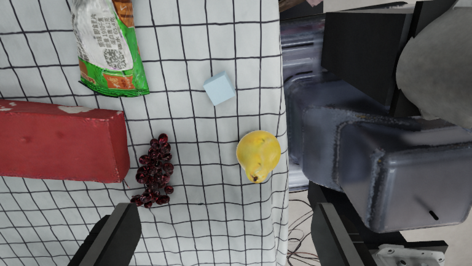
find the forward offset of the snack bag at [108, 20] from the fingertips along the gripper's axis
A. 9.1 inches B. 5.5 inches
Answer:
A. 9.1 inches
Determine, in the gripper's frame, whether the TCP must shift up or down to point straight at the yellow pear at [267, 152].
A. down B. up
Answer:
A. down
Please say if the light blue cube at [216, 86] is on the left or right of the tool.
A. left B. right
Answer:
A. left
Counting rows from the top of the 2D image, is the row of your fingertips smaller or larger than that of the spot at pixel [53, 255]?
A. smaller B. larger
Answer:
A. smaller
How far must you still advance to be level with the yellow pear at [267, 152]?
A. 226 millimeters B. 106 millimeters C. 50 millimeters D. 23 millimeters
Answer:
A. 226 millimeters
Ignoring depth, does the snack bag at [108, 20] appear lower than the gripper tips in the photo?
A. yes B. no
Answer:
B. no
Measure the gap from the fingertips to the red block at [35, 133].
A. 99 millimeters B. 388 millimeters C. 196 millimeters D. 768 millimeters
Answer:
B. 388 millimeters
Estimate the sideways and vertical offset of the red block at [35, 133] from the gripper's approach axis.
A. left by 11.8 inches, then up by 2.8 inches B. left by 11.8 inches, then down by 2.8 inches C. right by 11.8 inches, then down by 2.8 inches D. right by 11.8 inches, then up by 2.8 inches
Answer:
B. left by 11.8 inches, then down by 2.8 inches
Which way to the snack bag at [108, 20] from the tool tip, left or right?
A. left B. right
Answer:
A. left
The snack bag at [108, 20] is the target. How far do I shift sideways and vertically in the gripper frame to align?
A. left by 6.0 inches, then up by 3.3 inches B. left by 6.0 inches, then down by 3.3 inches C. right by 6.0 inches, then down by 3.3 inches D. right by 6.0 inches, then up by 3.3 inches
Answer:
A. left by 6.0 inches, then up by 3.3 inches
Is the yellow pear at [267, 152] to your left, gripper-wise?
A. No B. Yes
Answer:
A. No
